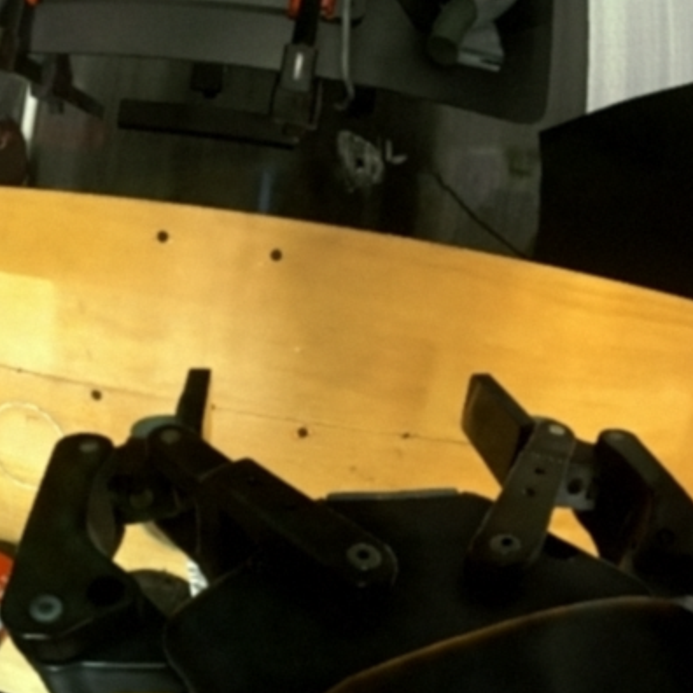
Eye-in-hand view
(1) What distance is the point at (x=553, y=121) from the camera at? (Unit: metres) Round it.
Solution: Roughly 1.17 m.
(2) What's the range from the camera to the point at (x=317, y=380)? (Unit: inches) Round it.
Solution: Roughly 14 in.
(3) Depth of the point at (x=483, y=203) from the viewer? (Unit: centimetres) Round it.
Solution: Roughly 120 cm.
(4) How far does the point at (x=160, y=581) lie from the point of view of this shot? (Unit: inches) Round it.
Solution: Roughly 15 in.
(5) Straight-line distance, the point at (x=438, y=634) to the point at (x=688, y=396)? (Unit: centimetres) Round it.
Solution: Roughly 46 cm.
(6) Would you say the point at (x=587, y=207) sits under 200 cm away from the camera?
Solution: Yes.
